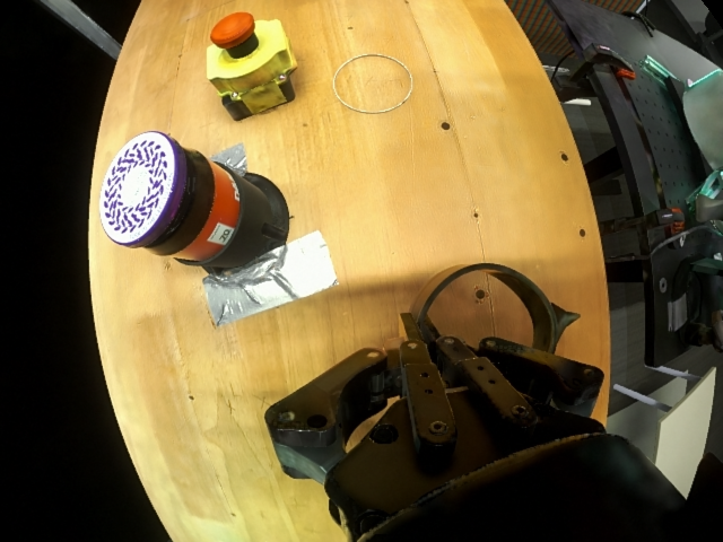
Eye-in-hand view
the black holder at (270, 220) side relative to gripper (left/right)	left
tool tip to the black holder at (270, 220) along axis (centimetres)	9.1
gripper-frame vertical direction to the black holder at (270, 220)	up
